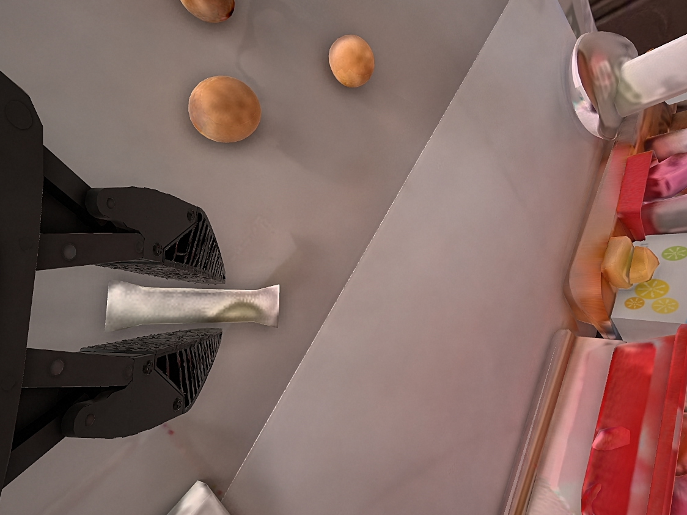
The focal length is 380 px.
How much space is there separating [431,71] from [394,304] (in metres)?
0.22

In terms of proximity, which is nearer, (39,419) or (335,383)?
(39,419)

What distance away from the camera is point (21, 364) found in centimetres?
6.7

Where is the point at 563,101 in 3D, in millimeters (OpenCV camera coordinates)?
(289, -205, 493)

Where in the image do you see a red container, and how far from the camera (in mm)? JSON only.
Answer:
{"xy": [624, 210], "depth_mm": 439}

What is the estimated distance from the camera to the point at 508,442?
0.36m

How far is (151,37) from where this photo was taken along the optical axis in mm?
212

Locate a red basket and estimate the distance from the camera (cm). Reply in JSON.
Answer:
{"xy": [635, 468], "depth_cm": 28.3}

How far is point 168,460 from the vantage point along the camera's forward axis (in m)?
0.20

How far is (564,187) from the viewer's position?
47.5cm

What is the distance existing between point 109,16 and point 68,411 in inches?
7.96

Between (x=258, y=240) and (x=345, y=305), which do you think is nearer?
(x=258, y=240)

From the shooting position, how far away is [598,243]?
43.5 cm

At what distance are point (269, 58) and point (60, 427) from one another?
0.773ft

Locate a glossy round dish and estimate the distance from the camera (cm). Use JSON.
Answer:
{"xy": [589, 74], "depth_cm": 48.8}

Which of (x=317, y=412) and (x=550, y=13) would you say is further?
(x=550, y=13)

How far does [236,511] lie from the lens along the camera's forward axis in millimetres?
214

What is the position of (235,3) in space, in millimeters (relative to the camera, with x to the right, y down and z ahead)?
(-68, -161, 242)

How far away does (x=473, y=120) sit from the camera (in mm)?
376

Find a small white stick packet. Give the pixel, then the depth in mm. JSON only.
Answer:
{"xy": [123, 299], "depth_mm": 171}
